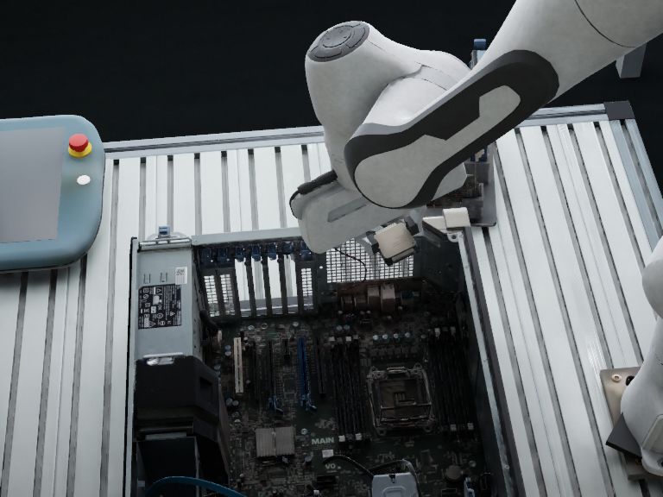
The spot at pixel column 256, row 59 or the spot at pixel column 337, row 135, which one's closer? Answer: In the comparison between the spot at pixel column 337, row 135 and the spot at pixel column 256, row 59, the closer to the camera is the spot at pixel column 337, row 135.
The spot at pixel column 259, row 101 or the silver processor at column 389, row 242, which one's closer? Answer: In the comparison between the silver processor at column 389, row 242 and the spot at pixel column 259, row 101, the closer to the camera is the silver processor at column 389, row 242.
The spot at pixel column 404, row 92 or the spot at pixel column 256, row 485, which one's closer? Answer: In the comparison between the spot at pixel column 256, row 485 and the spot at pixel column 404, row 92, the closer to the camera is the spot at pixel column 404, row 92.
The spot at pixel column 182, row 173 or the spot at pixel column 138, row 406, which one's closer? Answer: In the comparison between the spot at pixel column 138, row 406 and the spot at pixel column 182, row 173, the closer to the camera is the spot at pixel column 138, row 406.
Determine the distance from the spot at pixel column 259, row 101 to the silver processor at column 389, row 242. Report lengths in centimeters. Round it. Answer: Straight-line distance, the spot at pixel column 259, row 101 to the silver processor at column 389, row 242: 175cm.
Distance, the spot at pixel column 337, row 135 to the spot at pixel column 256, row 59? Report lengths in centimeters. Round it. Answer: Straight-line distance, the spot at pixel column 337, row 135 to the spot at pixel column 256, row 59: 200cm.
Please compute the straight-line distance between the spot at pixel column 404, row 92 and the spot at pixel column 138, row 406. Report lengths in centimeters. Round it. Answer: Straight-line distance, the spot at pixel column 404, row 92 to the spot at pixel column 138, row 406: 45cm.
